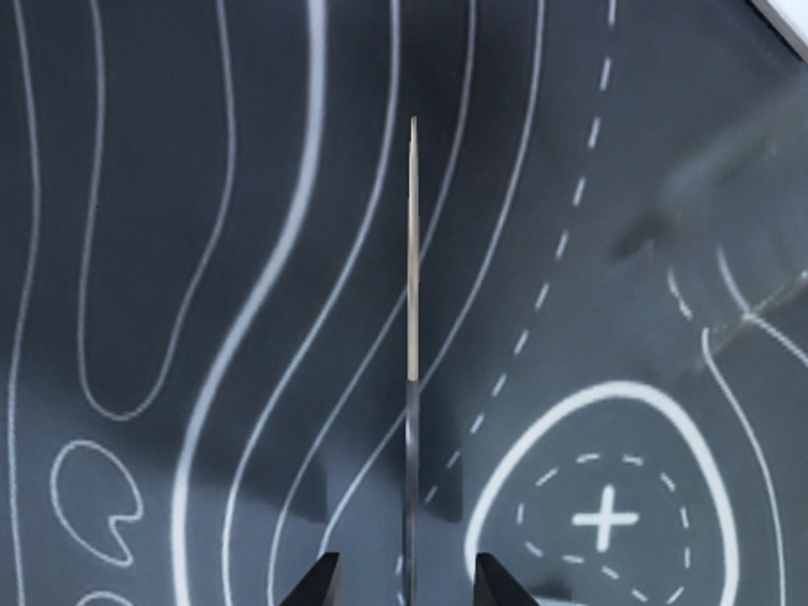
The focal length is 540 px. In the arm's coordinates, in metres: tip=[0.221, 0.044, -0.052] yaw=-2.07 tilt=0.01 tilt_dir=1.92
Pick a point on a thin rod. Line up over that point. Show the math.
Thin rod: at (410, 465)
Going straight down, the gripper lands at: (407, 539)
Gap right in the picture ≈ 0.001 m
Gap up in the picture ≈ 0.019 m
Picture right, in the arm's axes = (cos(yaw), sin(yaw)) = (cos(-2.07), sin(-2.07)) = (-0.479, -0.878)
Picture up, in the arm's axes = (-sin(yaw), cos(yaw)) = (0.878, -0.479)
Move = gap right × picture right + gap up × picture up = 0.001 × (-0.479, -0.878) + 0.019 × (0.878, -0.479) = (0.016, -0.010) m
New position = tip + move = (0.221, 0.044) + (0.016, -0.010) = (0.237, 0.034) m
Length of the move = √(0.016² + (-0.010)²) = 0.019 m
Already lined up (within 0.02 m)? 0.019 < 0.02, so yes
